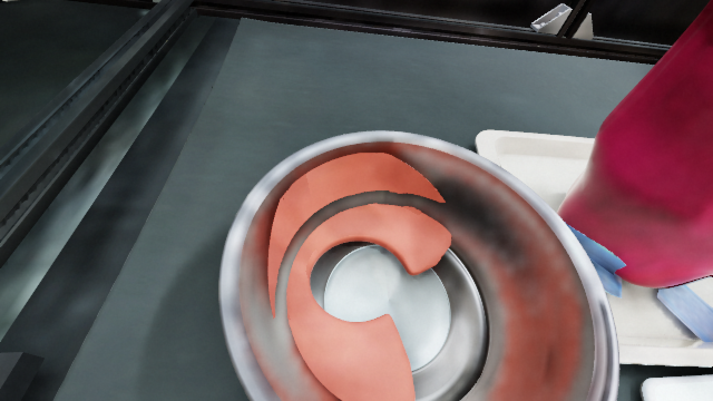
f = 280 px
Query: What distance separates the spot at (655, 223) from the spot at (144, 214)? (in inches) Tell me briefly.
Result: 9.1 inches or so.
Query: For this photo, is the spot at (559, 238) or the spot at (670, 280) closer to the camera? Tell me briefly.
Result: Should be the spot at (559, 238).
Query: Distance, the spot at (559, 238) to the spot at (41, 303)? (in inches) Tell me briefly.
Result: Around 8.0 inches, point to point.
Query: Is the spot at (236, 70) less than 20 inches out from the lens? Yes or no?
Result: Yes
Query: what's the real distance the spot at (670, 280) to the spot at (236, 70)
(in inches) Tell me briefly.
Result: Roughly 12.1 inches.
